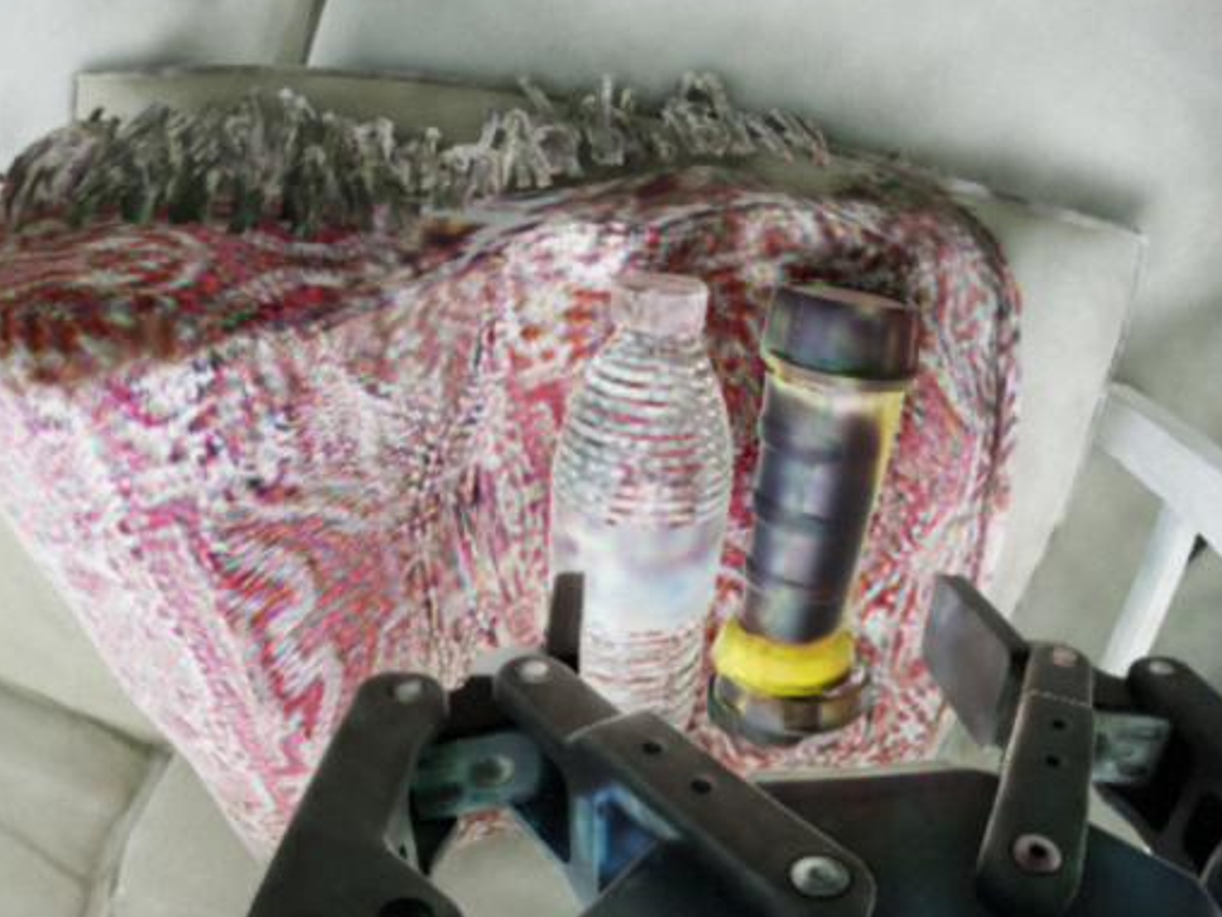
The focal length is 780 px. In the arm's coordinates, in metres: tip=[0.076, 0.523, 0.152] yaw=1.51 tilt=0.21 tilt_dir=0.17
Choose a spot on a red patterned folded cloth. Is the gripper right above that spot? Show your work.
Red patterned folded cloth: at (299, 518)
Where the gripper would land: (706, 444)
Offset right in the image: about -0.124 m
Offset up in the image: about -0.013 m
Image right, in the arm's axes = (cos(yaw), sin(yaw)) = (cos(1.51), sin(1.51)) = (0.061, 0.998)
Image up, in the arm's axes = (-sin(yaw), cos(yaw)) = (-0.998, 0.061)
Move = offset right * image right + offset up * image up = -0.124 * (0.061, 0.998) + (-0.013) * (-0.998, 0.061) = (0.005, -0.125) m
Goal = tip + move = (0.076, 0.523) + (0.005, -0.125) = (0.081, 0.398) m
Distance to move = sqrt(0.005^2 + (-0.125)^2) = 0.125 m
Lined up (within 0.02 m)? 0.125 >= 0.02, so no
